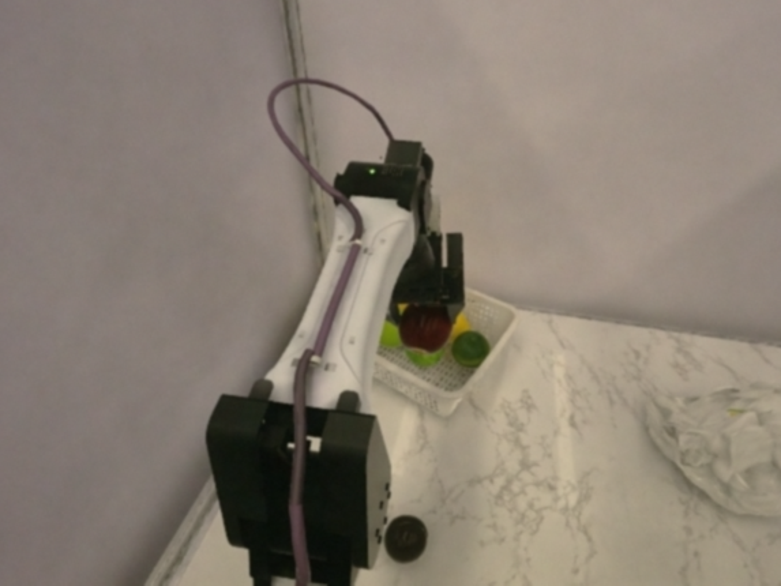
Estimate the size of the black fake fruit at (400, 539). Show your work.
Physical size ≈ 5.8 cm
Endpoints: (383, 539), (427, 539)
Apparent size = 427 - 383 = 44 px
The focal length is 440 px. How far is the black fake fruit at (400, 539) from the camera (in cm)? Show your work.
Distance from the camera = focal length * physical size / apparent size = 440 * 5.8 / 44 = 58.0 cm
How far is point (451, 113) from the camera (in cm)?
80.5
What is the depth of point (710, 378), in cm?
86.0
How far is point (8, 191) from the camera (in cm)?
37.0
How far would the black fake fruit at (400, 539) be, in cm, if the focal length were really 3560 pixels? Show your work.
Distance from the camera = focal length * physical size / apparent size = 3560 * 5.8 / 44 = 469.3 cm
